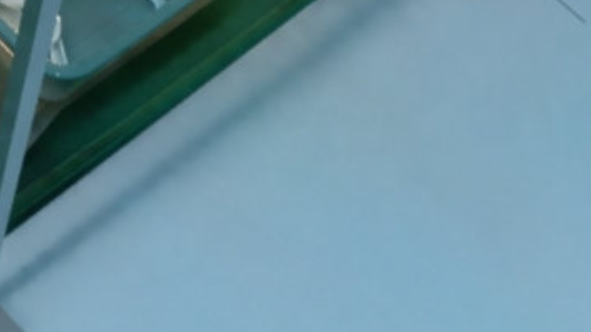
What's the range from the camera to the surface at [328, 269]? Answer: 46.7 inches
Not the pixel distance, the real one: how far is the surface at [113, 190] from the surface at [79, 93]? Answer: 3.8 inches
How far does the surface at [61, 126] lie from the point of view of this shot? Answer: 46.4 inches
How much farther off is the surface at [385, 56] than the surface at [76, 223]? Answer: 7.1 inches
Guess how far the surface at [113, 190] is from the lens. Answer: 45.8 inches
